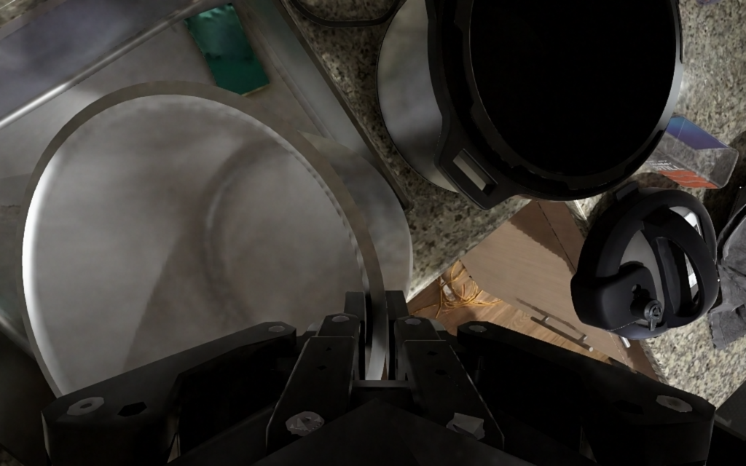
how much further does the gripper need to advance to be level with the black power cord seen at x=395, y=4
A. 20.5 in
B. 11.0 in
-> B
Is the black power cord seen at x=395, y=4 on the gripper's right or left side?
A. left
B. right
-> B
